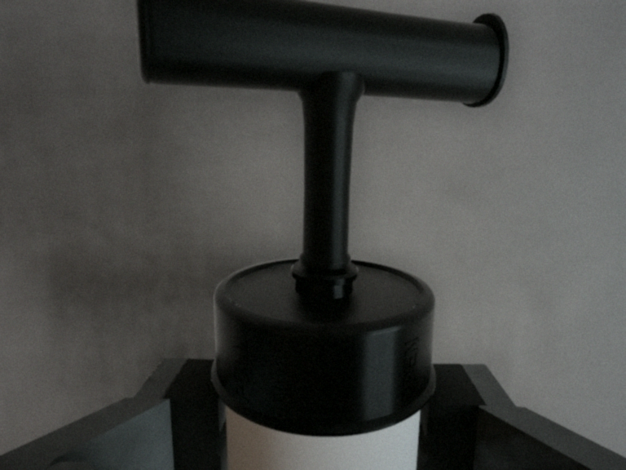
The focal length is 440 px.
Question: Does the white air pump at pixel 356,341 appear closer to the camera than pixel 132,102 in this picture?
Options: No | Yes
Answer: Yes

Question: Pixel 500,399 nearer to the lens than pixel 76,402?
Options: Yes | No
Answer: Yes

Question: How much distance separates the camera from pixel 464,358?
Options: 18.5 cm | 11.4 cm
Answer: 11.4 cm

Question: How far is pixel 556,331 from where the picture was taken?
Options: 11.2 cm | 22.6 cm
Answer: 11.2 cm

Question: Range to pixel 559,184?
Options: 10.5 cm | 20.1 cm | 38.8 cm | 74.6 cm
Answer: 10.5 cm

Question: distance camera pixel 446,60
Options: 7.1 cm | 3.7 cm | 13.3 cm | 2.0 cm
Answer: 7.1 cm

